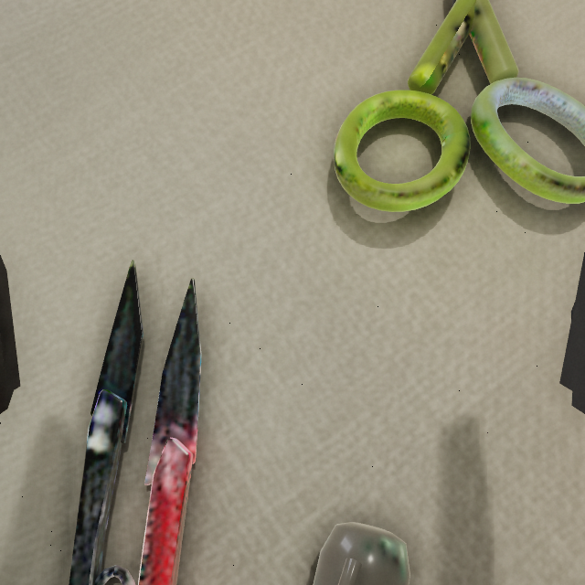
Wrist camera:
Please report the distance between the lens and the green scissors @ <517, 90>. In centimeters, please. 14.0 cm
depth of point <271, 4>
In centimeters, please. 15.4 cm
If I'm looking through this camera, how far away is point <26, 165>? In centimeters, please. 14.1 cm
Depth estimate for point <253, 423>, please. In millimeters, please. 126 mm
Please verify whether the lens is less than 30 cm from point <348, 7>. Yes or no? yes
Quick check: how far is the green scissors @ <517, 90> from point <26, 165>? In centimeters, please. 11.6 cm
